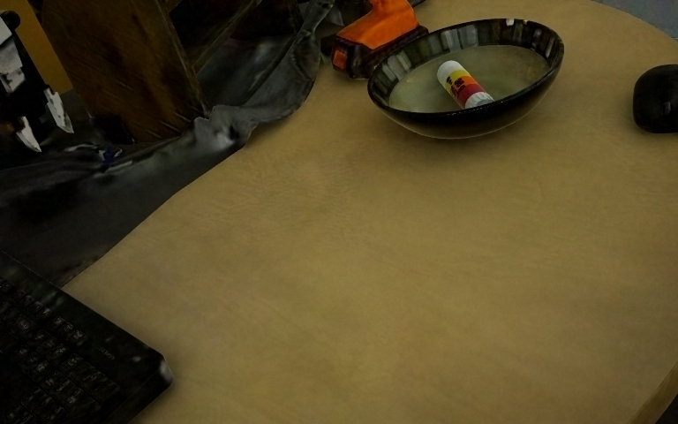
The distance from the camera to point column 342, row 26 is 115.6 centimeters.
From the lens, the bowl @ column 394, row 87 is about 86.6 centimeters away.
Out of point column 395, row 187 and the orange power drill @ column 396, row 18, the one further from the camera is the orange power drill @ column 396, row 18.
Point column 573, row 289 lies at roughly 59.2 centimeters from the camera.
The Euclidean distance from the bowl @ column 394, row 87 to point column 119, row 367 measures 42.1 centimeters.
